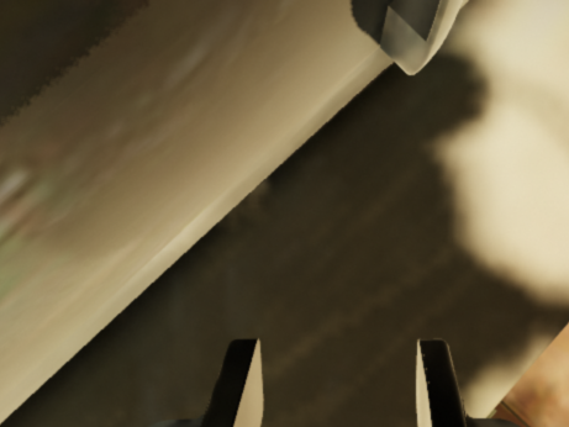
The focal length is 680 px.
How do I get my jaws over to the spot at pixel <46, 157>? Need all three directions.
A. right: 0.069 metres, up: 0.051 metres, forward: 0.012 metres
B. left: 0.069 metres, up: 0.051 metres, forward: 0.012 metres
C. right: 0.069 metres, down: 0.051 metres, forward: 0.012 metres
D. left: 0.069 metres, down: 0.051 metres, forward: 0.012 metres
-> B. left: 0.069 metres, up: 0.051 metres, forward: 0.012 metres
How do I get my jaws over to the spot at pixel <64, 227>? Need all three directions.
A. left: 0.079 metres, down: 0.023 metres, forward: 0.037 metres
B. right: 0.079 metres, down: 0.023 metres, forward: 0.037 metres
C. right: 0.079 metres, up: 0.023 metres, forward: 0.037 metres
D. left: 0.079 metres, up: 0.023 metres, forward: 0.037 metres
-> D. left: 0.079 metres, up: 0.023 metres, forward: 0.037 metres
side-to-side offset of the spot at pixel <106, 302> from fingertips
A. left: 0.102 metres
B. right: 0.102 metres
-> A. left: 0.102 metres
